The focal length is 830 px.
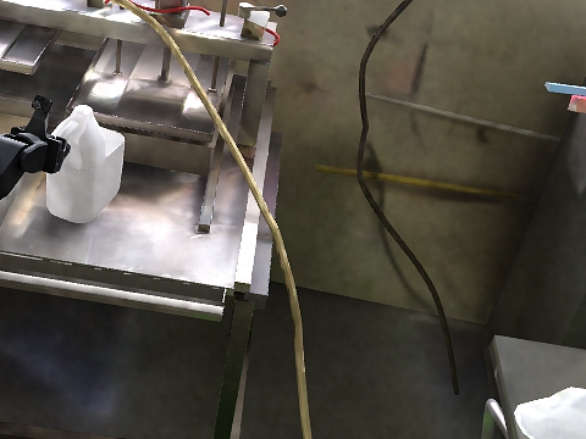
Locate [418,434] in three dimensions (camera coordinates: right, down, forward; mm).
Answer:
(382, 658, 2527)

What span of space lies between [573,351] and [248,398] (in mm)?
1104

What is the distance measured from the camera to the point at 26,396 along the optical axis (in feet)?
7.886

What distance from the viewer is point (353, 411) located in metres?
2.560

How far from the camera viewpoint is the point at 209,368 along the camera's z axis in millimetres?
2605

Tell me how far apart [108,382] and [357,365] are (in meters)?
0.796

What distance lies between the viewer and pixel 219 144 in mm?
2111

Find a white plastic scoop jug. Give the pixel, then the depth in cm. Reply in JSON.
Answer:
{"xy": [84, 167], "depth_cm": 170.5}

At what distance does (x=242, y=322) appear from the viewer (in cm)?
176.2

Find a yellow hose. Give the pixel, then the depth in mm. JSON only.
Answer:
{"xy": [189, 73], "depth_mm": 1961}

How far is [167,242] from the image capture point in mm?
1799

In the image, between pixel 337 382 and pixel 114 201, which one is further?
pixel 337 382

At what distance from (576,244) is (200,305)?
3.552 ft

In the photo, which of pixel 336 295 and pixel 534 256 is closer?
pixel 534 256

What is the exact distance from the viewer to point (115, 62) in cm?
218.4

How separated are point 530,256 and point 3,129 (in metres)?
1.567

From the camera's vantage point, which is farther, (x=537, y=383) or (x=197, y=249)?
(x=197, y=249)

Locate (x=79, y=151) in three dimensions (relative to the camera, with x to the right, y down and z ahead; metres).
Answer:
(-0.429, -0.137, 1.687)

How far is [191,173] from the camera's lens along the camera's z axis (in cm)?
202.6
